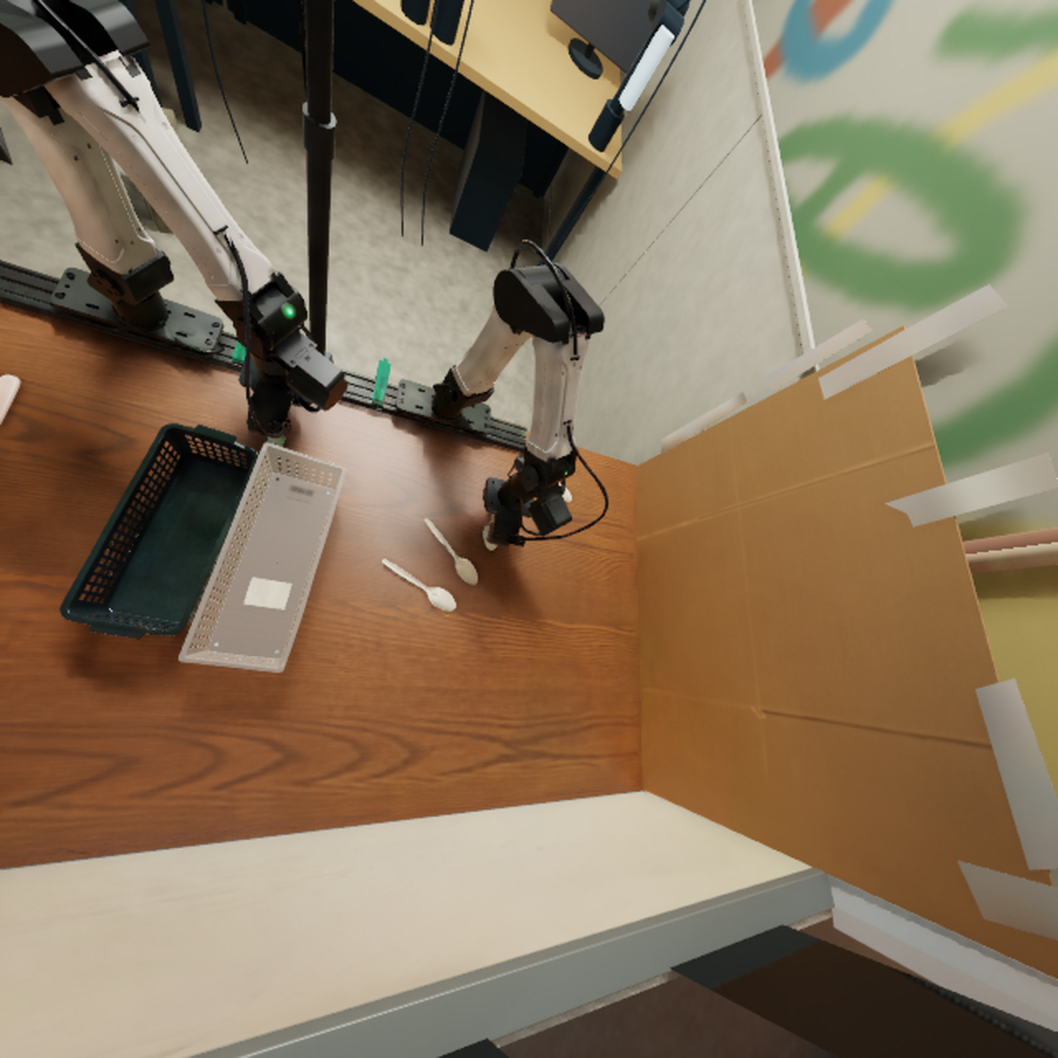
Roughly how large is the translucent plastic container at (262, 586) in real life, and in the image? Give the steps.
True size ≈ 33.9 cm
Opposite edges: (230, 667), (301, 453)
Size in the image = √((301 - 230)² + (667 - 453)²) = 225 px
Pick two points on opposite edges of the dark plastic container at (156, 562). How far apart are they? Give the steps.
True size ≈ 30.6 cm
Opposite edges: (114, 634), (226, 433)
Size in the image = √((226 - 114)² + (634 - 433)²) = 230 px
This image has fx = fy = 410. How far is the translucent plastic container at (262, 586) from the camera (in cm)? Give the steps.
Depth = focal length × true size / size in the image = 410 × 33.9 / 225 = 61.8 cm
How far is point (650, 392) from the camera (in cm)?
118.4
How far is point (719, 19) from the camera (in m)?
1.206
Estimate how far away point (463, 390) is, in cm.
72.2
